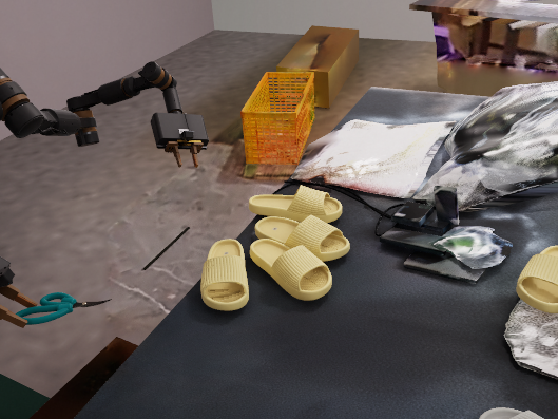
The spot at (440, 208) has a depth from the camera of 4.9 feet.
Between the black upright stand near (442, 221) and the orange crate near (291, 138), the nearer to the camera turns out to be the black upright stand.
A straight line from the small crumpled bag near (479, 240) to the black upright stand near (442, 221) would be 0.4 feet long.
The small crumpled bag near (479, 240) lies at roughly 4.8 feet from the camera.
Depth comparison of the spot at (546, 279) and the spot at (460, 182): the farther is the spot at (460, 182).
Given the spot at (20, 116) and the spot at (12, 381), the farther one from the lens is the spot at (12, 381).
